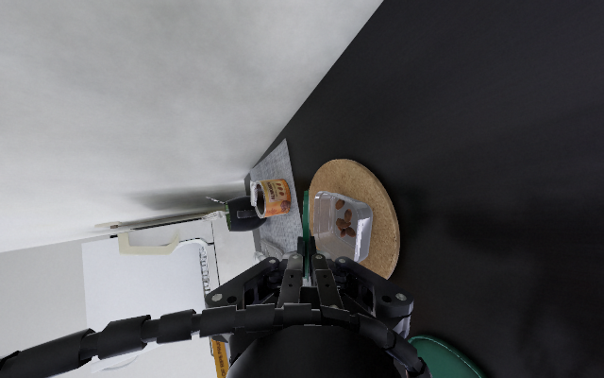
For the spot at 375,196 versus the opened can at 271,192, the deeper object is the opened can at 271,192.
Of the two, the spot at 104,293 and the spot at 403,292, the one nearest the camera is the spot at 403,292.
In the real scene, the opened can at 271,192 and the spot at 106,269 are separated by 151.4 cm, point to point.
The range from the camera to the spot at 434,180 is 17.9 cm.
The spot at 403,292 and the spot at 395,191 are 11.6 cm apart.
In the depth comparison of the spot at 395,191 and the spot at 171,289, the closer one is the spot at 395,191.
